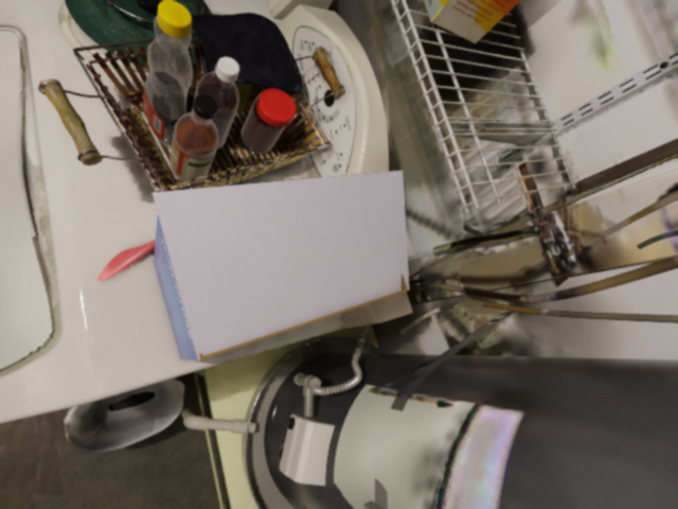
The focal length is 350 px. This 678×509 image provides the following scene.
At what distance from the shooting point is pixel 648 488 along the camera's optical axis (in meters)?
0.291

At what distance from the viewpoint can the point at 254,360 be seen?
1.090 meters

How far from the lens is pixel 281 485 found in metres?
0.945

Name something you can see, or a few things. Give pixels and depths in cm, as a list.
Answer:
- yellow capped bottle (177, 79): 48.0 cm
- black capped bottle (194, 130): 49.0 cm
- cardboard box (241, 273): 36.3 cm
- wicker basket (76, 130): 43.0 cm

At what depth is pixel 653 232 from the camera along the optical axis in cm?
58.1

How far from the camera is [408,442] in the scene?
0.527 meters

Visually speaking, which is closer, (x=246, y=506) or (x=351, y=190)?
(x=351, y=190)

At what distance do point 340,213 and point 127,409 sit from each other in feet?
4.099

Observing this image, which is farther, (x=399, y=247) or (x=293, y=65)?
(x=293, y=65)

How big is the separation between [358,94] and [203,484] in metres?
1.421

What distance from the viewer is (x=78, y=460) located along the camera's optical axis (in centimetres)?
115.9

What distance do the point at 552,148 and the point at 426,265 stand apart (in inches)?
17.69

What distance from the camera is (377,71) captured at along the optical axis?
1056 mm

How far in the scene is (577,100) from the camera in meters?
0.646

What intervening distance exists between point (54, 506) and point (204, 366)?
41.77 inches

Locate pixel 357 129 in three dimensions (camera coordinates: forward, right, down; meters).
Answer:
(0.660, 0.035, -0.233)

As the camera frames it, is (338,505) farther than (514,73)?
No

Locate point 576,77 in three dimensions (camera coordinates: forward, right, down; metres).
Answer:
(0.641, 0.432, -0.321)
